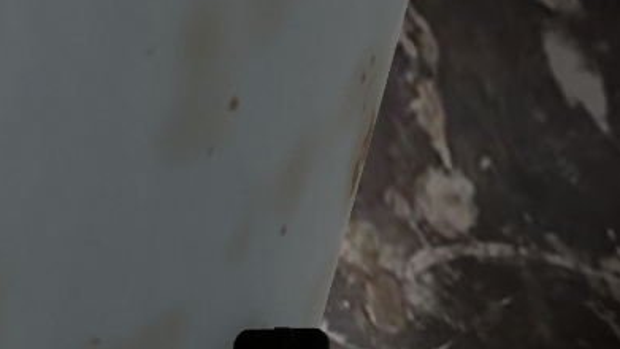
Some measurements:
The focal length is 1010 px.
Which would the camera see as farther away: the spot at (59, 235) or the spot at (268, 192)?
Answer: the spot at (268, 192)
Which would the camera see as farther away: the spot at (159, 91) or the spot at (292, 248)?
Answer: the spot at (292, 248)
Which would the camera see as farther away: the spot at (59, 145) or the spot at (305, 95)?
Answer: the spot at (305, 95)
